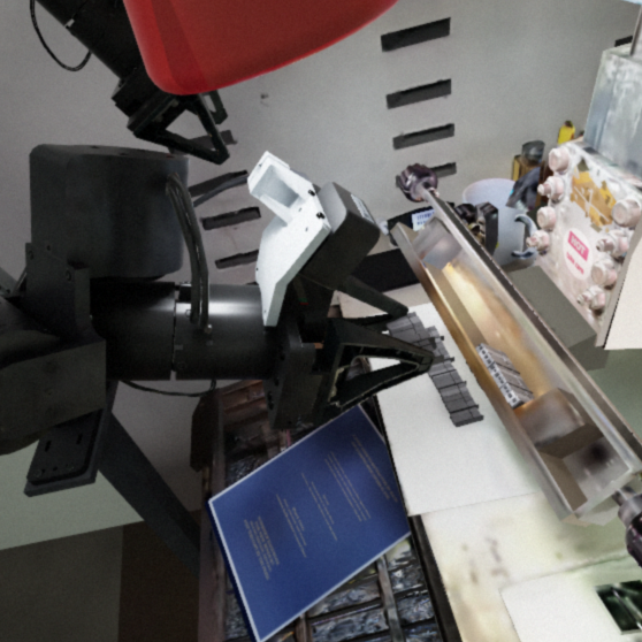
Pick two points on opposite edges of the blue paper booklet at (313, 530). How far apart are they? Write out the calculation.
Real size ≈ 21.1 cm
Edge pixels: (268, 461), (346, 580)
Size in pixels = √((346 - 268)² + (580 - 461)²) = 142 px
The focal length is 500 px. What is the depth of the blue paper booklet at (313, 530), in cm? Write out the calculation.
Distance from the camera = focal length × real size / size in pixels = 500 × 21.1 / 142 = 74.3 cm
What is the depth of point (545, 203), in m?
0.785
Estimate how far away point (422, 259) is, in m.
0.371
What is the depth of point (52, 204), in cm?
22.7
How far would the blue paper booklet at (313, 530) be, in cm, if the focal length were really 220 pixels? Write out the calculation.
Distance from the camera = focal length × real size / size in pixels = 220 × 21.1 / 142 = 32.7 cm
